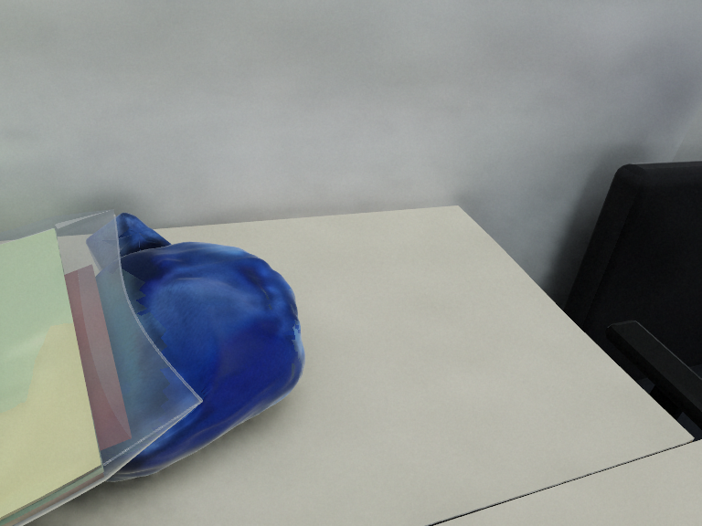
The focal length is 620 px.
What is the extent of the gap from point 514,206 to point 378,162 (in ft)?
0.82

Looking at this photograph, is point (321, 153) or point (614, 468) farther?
point (321, 153)

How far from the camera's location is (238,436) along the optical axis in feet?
1.50

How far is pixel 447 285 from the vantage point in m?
0.67

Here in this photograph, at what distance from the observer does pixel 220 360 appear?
39.2 cm

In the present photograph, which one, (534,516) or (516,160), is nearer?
(534,516)

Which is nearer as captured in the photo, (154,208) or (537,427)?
(537,427)

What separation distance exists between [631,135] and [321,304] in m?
0.57

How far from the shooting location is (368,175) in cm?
74.9

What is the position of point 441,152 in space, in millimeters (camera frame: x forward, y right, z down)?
(773, 113, -138)

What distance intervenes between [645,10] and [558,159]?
209mm

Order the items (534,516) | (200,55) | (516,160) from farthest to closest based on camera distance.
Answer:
(516,160) > (200,55) > (534,516)

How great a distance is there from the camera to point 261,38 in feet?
1.97

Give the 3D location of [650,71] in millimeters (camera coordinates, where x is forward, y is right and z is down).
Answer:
(835, 406, -260)

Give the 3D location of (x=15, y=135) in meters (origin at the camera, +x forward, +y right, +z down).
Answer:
(0.562, -0.305, -0.116)

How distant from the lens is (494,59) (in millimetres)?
722

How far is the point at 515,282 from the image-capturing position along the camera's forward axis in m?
0.69

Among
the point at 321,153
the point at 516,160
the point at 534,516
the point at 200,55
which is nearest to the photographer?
the point at 534,516

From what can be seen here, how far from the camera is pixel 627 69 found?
2.678 feet

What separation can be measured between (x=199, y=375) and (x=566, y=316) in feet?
1.37

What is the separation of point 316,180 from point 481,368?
0.972 feet

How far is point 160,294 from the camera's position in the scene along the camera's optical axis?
43.4 cm

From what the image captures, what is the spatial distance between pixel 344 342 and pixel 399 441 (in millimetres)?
115
